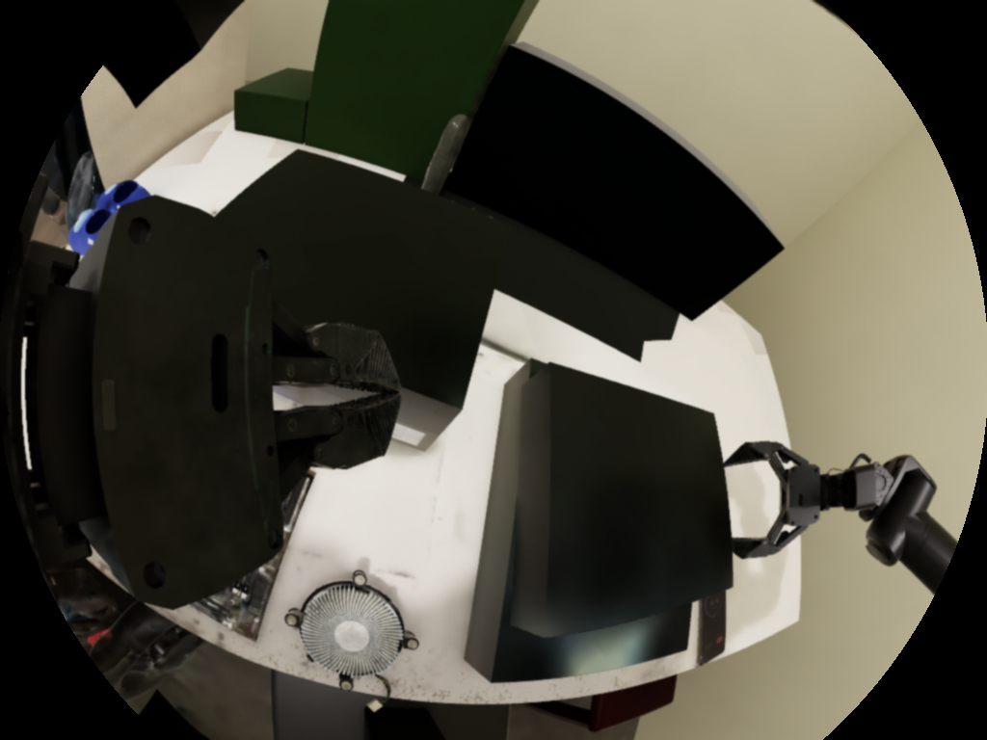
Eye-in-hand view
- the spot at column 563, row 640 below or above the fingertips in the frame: below
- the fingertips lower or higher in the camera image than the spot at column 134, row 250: lower
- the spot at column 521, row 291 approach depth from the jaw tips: 329 millimeters
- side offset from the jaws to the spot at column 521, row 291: 62 millimeters right
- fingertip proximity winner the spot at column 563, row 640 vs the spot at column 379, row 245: the spot at column 379, row 245
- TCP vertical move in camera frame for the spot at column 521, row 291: up
